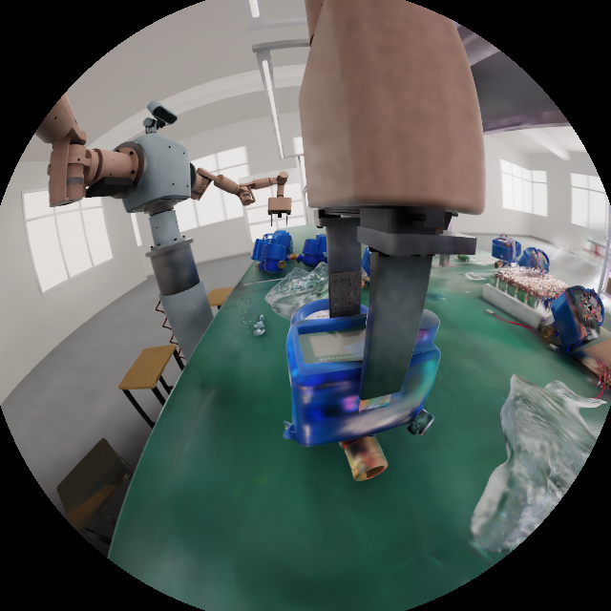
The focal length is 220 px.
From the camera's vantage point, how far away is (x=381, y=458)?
0.128 meters

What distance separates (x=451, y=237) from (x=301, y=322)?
12.7 cm

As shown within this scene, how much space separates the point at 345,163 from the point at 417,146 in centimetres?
2.8

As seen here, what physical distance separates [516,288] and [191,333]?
0.987m

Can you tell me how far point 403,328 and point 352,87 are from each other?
0.312ft

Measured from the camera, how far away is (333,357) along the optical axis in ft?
0.449

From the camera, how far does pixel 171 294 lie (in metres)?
0.643

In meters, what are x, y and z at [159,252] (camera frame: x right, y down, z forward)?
(-0.451, -0.164, 0.570)

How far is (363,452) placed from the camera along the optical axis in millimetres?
135

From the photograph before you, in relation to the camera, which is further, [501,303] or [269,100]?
[269,100]

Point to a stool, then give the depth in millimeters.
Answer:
[153, 367], 873 millimeters

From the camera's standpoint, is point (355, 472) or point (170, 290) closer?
point (355, 472)

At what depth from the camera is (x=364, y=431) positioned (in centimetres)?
14.1

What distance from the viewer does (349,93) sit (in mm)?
43

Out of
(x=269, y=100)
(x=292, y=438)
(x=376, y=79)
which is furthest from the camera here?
(x=269, y=100)

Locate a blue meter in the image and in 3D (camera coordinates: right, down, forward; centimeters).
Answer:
(555,307), at (49.1, 0.5, 23.3)

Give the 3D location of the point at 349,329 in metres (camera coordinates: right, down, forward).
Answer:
(0.034, 0.019, 0.167)

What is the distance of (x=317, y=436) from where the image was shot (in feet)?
0.441

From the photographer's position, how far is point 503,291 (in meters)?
0.391
